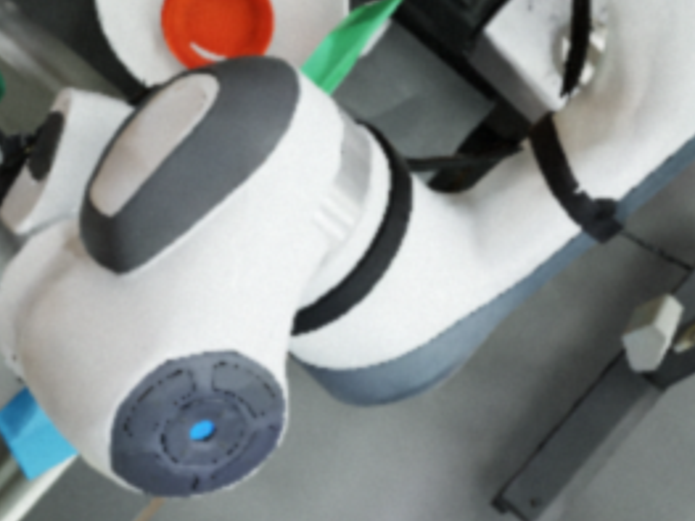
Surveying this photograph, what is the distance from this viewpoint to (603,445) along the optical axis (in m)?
1.87

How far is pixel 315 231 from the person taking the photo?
1.943 ft

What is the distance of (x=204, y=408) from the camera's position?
0.56 meters

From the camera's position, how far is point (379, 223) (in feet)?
2.02

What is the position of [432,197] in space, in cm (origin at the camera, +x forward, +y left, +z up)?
(65.7, -3.7, 2.8)

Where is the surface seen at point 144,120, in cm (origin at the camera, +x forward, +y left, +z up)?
(61.3, 8.2, 5.6)

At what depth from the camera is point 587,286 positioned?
206.1 centimetres

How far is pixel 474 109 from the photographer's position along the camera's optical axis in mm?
1152

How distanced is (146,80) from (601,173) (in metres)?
0.49

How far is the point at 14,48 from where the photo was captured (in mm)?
1102

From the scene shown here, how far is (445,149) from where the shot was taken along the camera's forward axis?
3.736ft

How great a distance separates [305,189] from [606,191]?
0.414 feet

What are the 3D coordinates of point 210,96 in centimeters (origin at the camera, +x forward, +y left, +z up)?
(59.4, 5.3, 6.4)

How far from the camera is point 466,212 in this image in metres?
0.66
